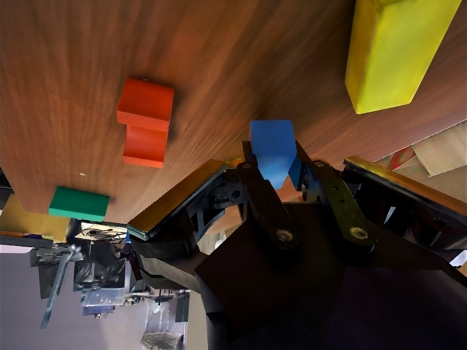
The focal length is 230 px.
Sideways distance, fingertips to the green rectangular block at (x=79, y=203)? Report lengths in cm. Digits only. Count right as positive.
Answer:
-21.5
Report the distance the green rectangular block at (x=79, y=203) lies ahead of the fingertips along the gripper's heading. Report lengths in cm. Digits only.
Answer:
7.7
